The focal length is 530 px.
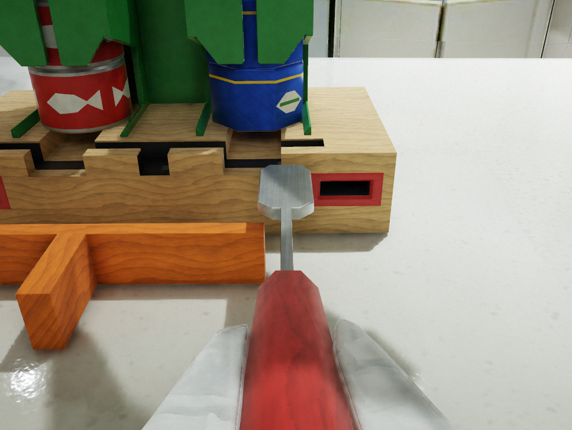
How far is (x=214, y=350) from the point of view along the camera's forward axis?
0.105m

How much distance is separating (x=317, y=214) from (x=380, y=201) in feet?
0.115

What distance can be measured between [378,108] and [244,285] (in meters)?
0.292

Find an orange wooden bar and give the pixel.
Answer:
(33, 260)

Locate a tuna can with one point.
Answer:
[68,112]

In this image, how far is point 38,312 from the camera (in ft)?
0.698

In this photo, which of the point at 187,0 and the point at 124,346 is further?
the point at 187,0

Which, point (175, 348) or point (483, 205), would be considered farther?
point (483, 205)

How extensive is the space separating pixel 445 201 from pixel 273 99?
0.128 metres

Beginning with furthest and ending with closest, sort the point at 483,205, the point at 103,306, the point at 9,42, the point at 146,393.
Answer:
the point at 483,205 → the point at 9,42 → the point at 103,306 → the point at 146,393

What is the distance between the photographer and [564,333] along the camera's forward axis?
0.760ft

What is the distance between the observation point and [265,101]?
0.297 meters

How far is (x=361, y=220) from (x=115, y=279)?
13.4 centimetres

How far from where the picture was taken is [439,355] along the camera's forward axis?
0.724 ft

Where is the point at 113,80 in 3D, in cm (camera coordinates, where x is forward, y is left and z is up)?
(30.3, 9.9, 7.7)

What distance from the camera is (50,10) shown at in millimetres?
267

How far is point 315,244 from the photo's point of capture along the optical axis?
0.967 feet

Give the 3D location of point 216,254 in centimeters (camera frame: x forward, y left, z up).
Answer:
(25.3, 3.3, -1.9)

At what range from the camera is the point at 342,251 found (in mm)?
288
